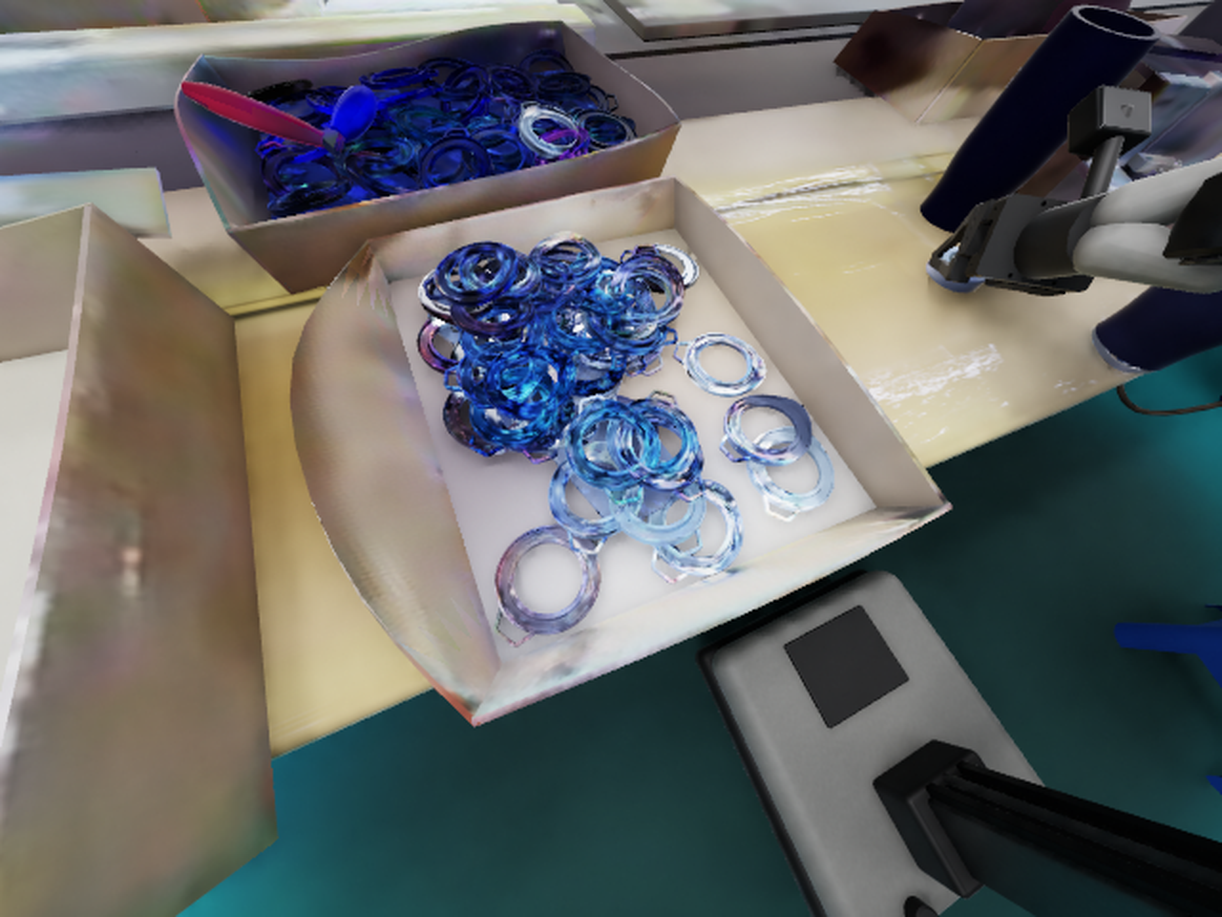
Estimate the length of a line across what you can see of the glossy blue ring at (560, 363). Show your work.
Real size ≈ 7.3 cm
Edges: (487, 369), (570, 395)
Size in pixels = √((570 − 487)² + (395 − 369)²) = 87 px
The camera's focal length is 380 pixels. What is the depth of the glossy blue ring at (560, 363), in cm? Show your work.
Distance from the camera = focal length × real size ÷ size in pixels = 380 × 7.3 ÷ 87 = 31.9 cm
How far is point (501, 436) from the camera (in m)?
0.284
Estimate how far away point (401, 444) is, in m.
0.285
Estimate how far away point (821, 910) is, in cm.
64.9
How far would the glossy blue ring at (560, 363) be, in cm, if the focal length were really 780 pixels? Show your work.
Distance from the camera = focal length × real size ÷ size in pixels = 780 × 7.3 ÷ 87 = 65.4 cm
